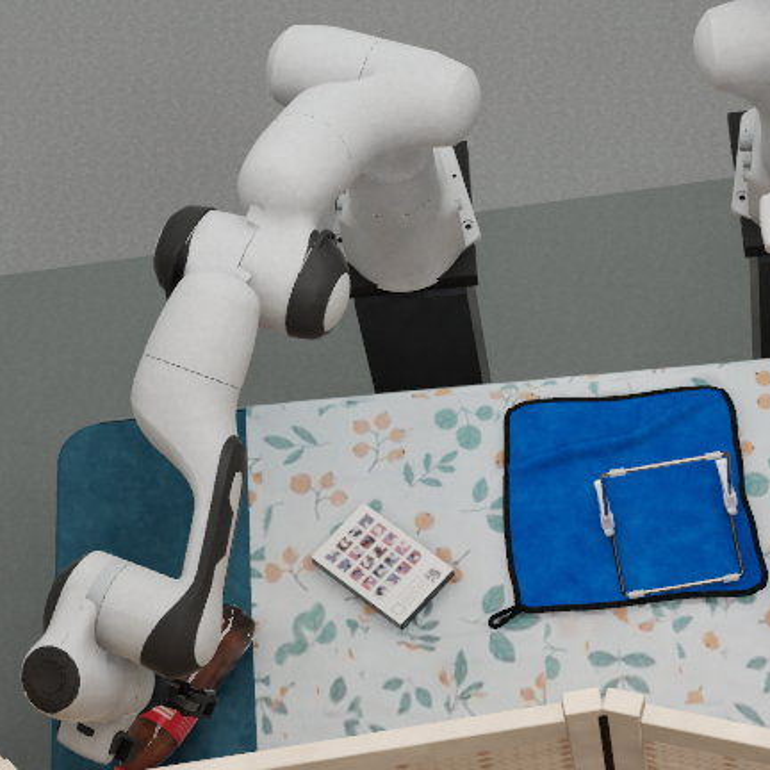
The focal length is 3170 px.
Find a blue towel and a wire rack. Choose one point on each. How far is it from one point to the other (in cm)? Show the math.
Blue towel: at (549, 521), depth ~ 372.9 cm
Wire rack: at (606, 524), depth ~ 369.8 cm
Difference across the image ~ 6.6 cm
Depth difference = 372.9 - 369.8 = 3.1 cm
Straight-line distance = sqrt(difference across the image**2 + depth difference**2) = sqrt(6.6**2 + 3.1**2) = 7.3 cm
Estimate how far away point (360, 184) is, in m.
3.75
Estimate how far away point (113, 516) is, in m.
3.80
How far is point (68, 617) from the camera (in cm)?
330.8
